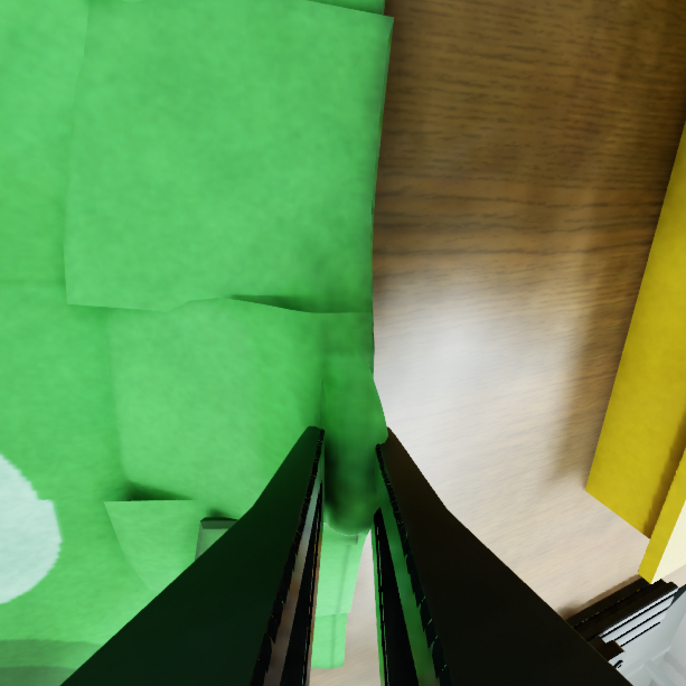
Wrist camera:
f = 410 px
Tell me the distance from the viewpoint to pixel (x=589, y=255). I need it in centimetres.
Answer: 19.4
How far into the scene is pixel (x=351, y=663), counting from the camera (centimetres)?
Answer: 24.2
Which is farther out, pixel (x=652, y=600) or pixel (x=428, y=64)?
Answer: pixel (x=652, y=600)
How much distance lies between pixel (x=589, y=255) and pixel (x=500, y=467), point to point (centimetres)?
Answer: 12.0
